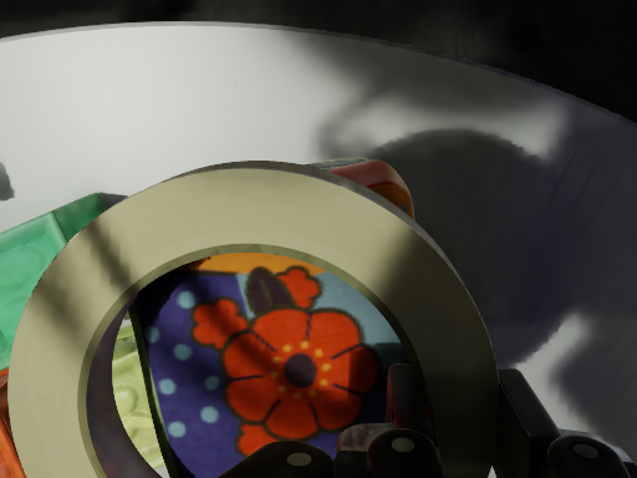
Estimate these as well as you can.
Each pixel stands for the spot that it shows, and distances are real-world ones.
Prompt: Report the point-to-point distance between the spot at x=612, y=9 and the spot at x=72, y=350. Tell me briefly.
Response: Around 102.8 centimetres, point to point.

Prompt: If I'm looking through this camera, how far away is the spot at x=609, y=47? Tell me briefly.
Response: Somewhere near 100.6 centimetres.

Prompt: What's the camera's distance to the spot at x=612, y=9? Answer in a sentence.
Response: The spot at x=612, y=9 sits about 99.5 centimetres away.

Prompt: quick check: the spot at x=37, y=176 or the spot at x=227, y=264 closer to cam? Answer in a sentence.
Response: The spot at x=227, y=264 is nearer the lens.

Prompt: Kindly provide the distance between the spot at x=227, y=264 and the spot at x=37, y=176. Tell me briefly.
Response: roughly 19.9 centimetres

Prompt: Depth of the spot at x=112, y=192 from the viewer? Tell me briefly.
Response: 33.2 centimetres, roughly.

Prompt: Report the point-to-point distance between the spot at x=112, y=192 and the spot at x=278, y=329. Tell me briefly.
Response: Approximately 18.6 centimetres.

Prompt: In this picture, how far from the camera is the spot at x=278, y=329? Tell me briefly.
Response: 17.5 centimetres, roughly.

